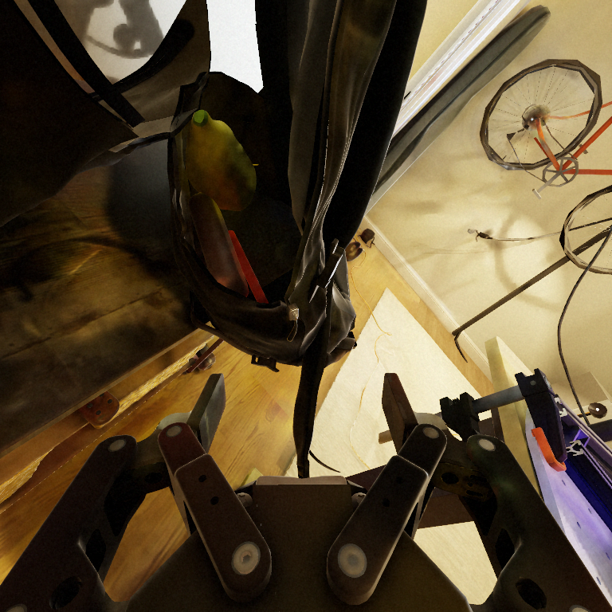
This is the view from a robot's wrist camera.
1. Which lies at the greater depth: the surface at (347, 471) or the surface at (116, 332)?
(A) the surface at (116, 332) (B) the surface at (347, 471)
B
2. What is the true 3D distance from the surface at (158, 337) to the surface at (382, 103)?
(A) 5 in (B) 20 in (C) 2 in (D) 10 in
D
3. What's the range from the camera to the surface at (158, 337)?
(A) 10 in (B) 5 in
A
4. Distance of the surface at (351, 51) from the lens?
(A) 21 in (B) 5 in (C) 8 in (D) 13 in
B
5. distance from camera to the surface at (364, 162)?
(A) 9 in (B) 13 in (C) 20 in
A
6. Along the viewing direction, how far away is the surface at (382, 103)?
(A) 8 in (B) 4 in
A
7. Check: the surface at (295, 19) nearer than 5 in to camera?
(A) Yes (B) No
B
